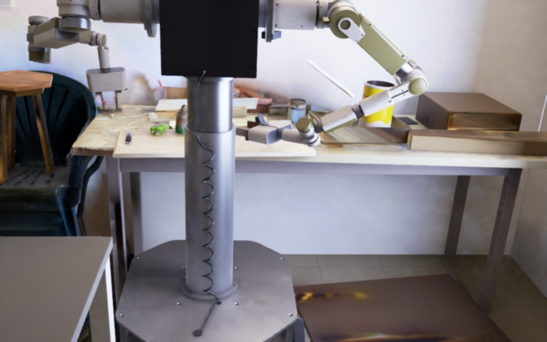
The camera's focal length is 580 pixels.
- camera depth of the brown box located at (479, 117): 7.5 feet
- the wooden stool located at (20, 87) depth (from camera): 7.0 feet
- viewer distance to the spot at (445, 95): 8.3 feet
